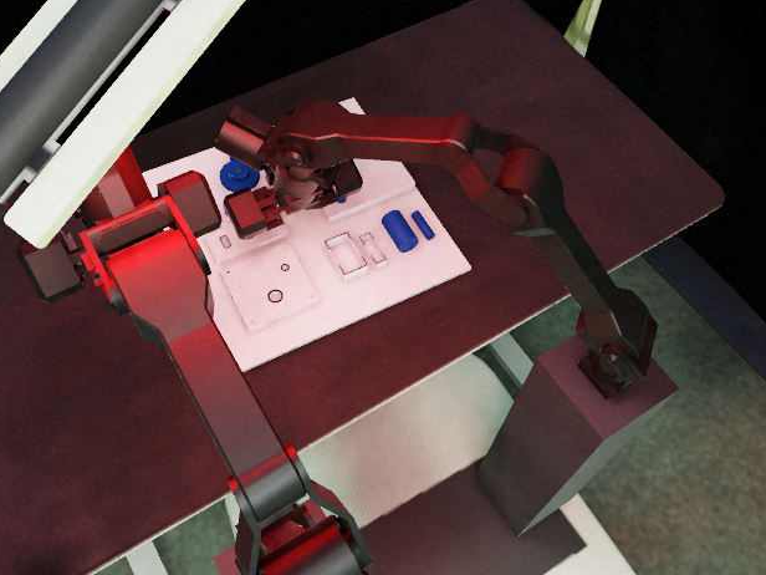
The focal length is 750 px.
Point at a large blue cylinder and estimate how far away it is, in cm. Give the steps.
Location: (398, 228)
Endpoints: (387, 212), (411, 249)
Size in pixels = √((411 − 387)² + (249 − 212)²) = 44 px
Real size ≈ 6.6 cm
Distance from the camera = focal length × real size ÷ size in pixels = 750 × 6.6 ÷ 44 = 112.5 cm
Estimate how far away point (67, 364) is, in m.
1.021
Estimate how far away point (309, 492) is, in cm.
51.3
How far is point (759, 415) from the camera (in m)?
1.951
